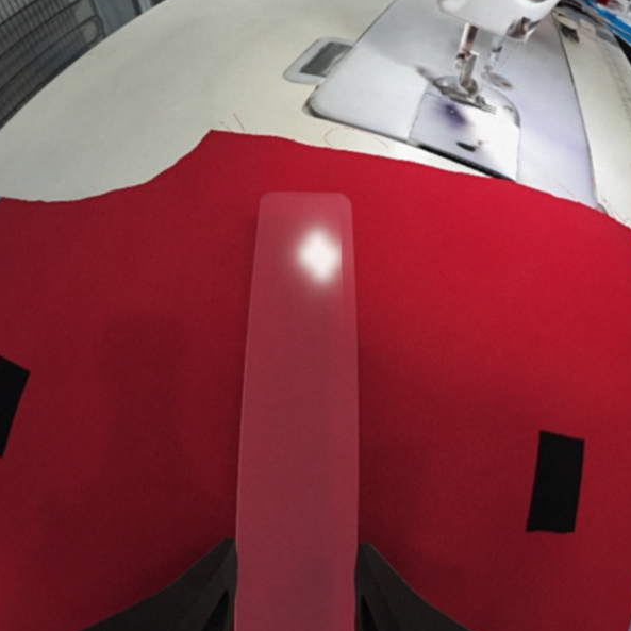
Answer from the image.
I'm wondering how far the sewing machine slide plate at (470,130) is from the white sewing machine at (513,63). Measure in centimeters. 13.4 cm.
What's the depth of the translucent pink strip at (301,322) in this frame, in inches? 4.8 in.
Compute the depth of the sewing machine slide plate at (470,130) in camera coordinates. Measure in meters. 0.194 m.
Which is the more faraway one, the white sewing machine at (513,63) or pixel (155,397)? The white sewing machine at (513,63).
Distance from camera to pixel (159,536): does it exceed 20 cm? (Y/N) N.
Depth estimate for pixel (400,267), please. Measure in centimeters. 15.5 cm.
